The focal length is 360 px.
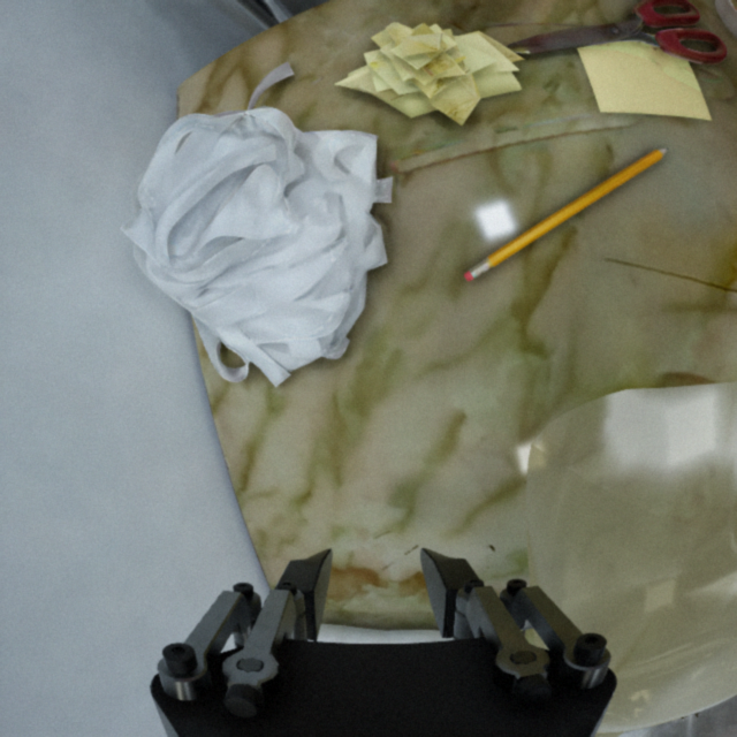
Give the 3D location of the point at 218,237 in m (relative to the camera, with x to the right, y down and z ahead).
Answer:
(-0.105, -0.091, 0.227)

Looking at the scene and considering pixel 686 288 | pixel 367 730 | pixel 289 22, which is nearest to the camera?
pixel 367 730

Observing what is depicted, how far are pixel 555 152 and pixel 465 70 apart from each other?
0.273 ft

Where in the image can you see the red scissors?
(595, 36)

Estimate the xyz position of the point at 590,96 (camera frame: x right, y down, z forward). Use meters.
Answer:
(0.160, -0.197, 0.174)

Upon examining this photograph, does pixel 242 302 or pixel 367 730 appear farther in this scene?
pixel 242 302

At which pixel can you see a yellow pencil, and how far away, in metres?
(609, 185), 0.181 metres

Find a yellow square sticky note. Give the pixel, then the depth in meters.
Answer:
(647, 83), 0.151 meters

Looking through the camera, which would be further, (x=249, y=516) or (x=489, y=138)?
(x=249, y=516)

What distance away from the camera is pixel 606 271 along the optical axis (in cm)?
20.0

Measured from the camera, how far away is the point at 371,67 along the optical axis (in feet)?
0.650

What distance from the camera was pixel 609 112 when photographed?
0.172 metres

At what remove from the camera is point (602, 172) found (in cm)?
18.6

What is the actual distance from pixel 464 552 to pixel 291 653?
25.1 cm

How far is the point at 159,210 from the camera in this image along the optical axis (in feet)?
0.710

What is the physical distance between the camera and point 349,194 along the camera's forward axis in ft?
0.735

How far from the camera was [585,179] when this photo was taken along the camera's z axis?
19.2 cm

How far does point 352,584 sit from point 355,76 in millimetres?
454

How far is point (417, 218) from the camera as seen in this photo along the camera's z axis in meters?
0.238

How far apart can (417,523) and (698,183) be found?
1.152 ft

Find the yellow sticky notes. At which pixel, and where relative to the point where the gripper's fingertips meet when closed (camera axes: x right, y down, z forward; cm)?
(361, 83), offset (-0.9, -30.2, 5.6)
